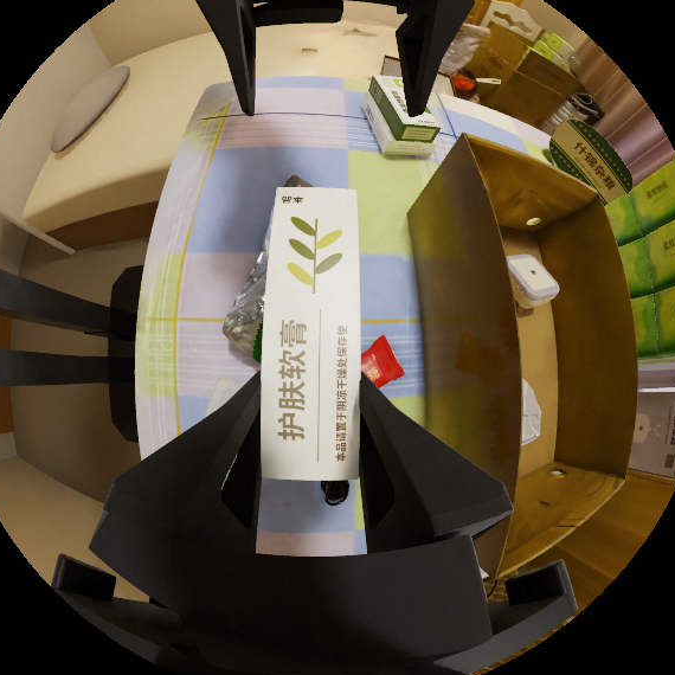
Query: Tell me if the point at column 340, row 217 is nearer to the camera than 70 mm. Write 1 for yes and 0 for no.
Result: 0
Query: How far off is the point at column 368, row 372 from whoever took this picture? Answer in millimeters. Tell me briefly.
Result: 228 mm or so.
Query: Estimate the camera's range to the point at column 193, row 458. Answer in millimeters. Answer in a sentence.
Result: I'd estimate 48 mm.
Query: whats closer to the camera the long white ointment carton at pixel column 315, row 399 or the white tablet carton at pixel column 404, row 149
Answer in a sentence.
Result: That would be the long white ointment carton.
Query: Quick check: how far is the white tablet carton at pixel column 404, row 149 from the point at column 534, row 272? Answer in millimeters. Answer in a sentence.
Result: I'd say 217 mm.
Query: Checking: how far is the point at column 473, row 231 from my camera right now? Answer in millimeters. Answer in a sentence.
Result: It's roughly 160 mm from the lens.
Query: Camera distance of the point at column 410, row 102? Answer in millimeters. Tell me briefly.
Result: About 95 mm.
